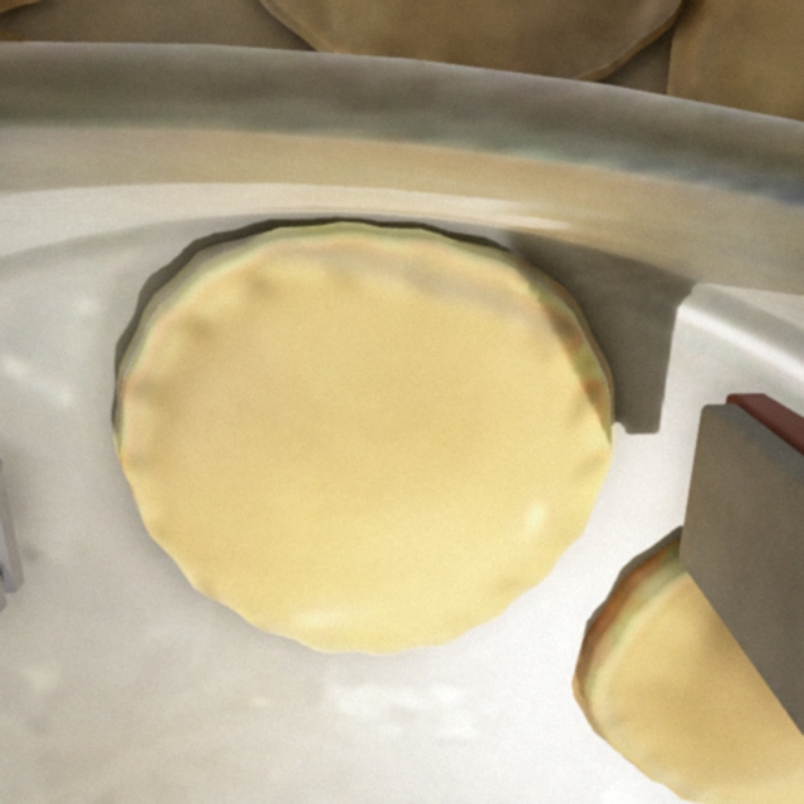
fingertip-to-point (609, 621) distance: 4.3cm
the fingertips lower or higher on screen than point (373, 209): lower
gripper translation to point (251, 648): 1.4cm left, 2.9cm down, 1.2cm forward
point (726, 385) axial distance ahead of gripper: 1.3cm
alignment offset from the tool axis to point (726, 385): 4.3cm right, 0.6cm up
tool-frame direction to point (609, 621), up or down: down
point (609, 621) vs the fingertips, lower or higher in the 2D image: lower
